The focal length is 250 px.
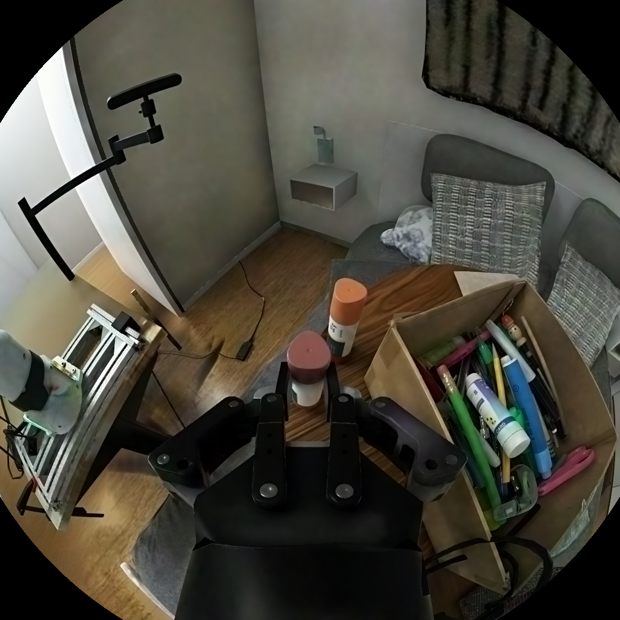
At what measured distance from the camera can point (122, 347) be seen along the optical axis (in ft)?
1.437

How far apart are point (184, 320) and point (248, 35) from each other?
1922 millimetres

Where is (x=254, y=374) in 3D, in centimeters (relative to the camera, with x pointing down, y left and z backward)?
(33.5, 28.7, -124.4)

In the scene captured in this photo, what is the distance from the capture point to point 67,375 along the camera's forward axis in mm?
329

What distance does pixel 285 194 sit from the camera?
1.807 metres

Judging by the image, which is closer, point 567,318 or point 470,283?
point 470,283

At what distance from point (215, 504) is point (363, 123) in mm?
1548

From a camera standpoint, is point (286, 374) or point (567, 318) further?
point (567, 318)

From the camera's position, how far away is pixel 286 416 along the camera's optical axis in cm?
13.5

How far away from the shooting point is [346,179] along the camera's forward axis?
4.182ft

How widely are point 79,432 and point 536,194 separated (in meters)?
1.429

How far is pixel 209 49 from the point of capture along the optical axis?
726 millimetres

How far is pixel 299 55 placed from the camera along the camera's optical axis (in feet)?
2.964

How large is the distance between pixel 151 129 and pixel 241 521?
2.151 ft

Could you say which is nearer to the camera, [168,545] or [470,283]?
[470,283]

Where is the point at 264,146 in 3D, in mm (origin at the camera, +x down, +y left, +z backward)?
(-1164, 322, -1498)

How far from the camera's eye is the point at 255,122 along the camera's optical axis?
1.307 m
